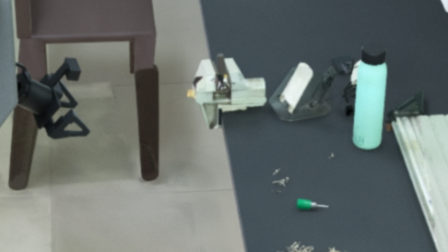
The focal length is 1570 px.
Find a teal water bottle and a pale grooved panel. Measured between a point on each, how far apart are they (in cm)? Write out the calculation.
Teal water bottle: pixel (369, 85), depth ~ 322.1 cm
Pale grooved panel: pixel (440, 190), depth ~ 315.5 cm
Difference across the image ~ 25.4 cm
Depth difference = 322.1 - 315.5 = 6.6 cm
Total distance = sqrt(difference across the image**2 + depth difference**2) = sqrt(25.4**2 + 6.6**2) = 26.2 cm
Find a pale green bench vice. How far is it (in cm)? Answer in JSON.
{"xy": [221, 90], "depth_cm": 335.0}
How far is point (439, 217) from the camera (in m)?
3.08
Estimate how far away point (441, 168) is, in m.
3.22
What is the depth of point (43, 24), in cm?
441.0
